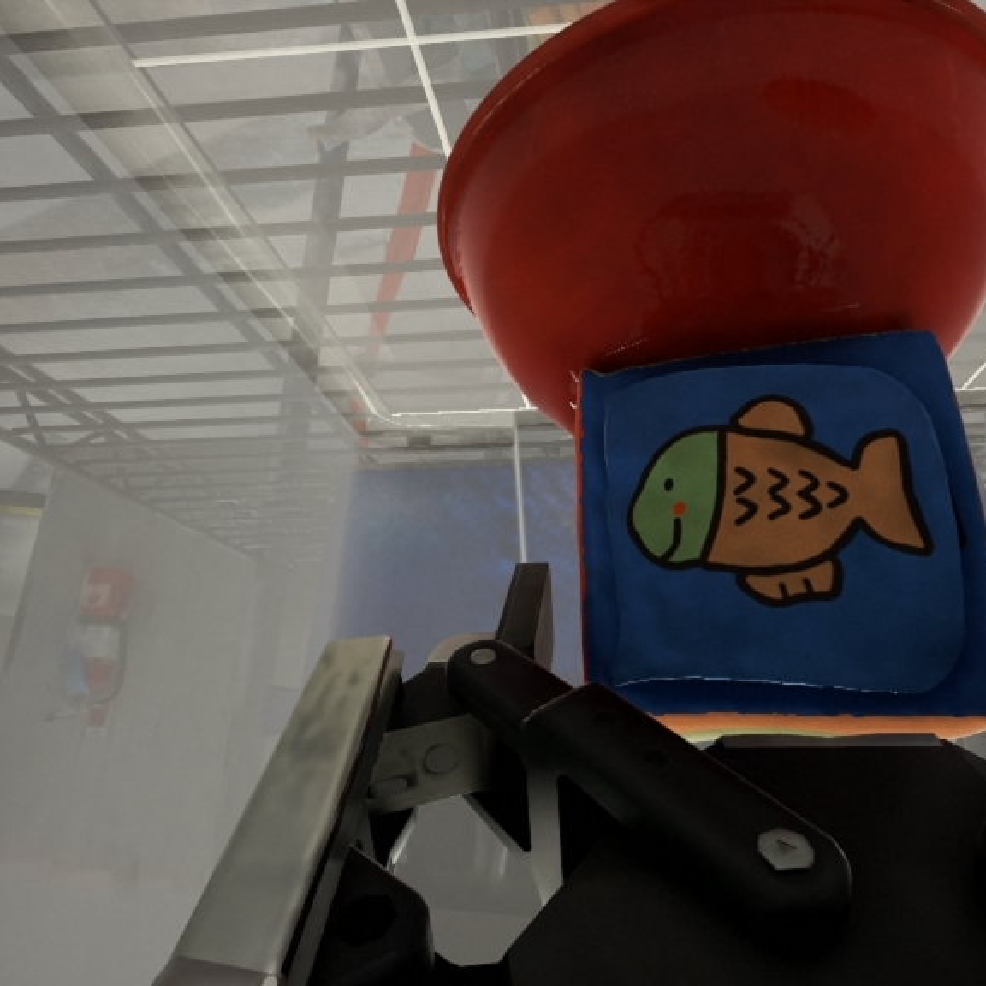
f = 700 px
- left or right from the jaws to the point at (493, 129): left
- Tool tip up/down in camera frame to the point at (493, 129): up
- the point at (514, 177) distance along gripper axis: 12 millimetres
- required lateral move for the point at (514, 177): left
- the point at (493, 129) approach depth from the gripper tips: 18 millimetres
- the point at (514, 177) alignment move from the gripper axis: left by 52 millimetres, up by 89 millimetres
